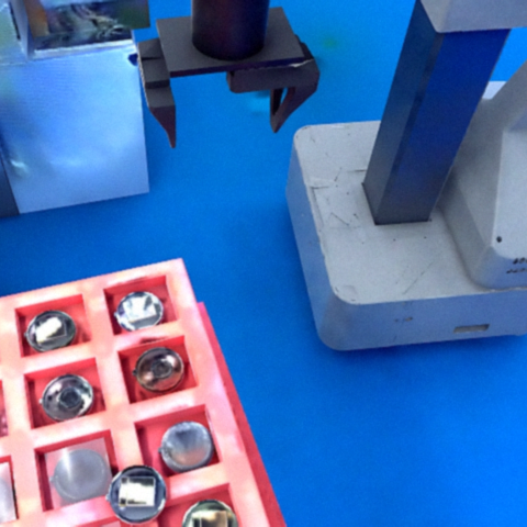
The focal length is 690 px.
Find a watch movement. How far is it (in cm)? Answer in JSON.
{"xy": [132, 489], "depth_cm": 53.1}
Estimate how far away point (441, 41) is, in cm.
106.8
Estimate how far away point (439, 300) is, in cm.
134.2
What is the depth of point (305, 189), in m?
1.50
